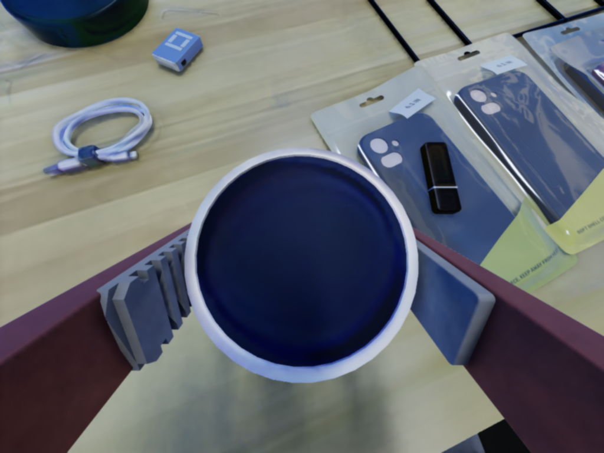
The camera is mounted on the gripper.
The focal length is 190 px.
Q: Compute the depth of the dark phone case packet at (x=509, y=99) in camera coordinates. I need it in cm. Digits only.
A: 17.5
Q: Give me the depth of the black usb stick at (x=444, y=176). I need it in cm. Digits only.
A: 14.5
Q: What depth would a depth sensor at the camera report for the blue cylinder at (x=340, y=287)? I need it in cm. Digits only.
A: 4.8
